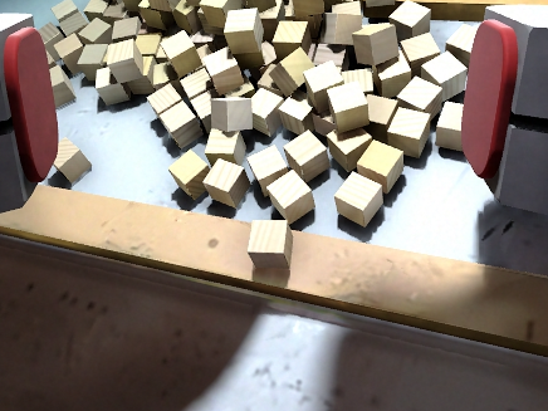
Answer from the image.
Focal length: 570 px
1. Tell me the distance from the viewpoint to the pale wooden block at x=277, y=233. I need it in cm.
15
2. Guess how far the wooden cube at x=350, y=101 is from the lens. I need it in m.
0.17
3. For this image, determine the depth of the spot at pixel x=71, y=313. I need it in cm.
17
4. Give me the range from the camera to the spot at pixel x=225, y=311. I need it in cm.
17
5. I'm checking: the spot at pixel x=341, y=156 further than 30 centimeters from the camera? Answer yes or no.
No.
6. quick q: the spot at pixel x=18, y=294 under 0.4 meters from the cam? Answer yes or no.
Yes.
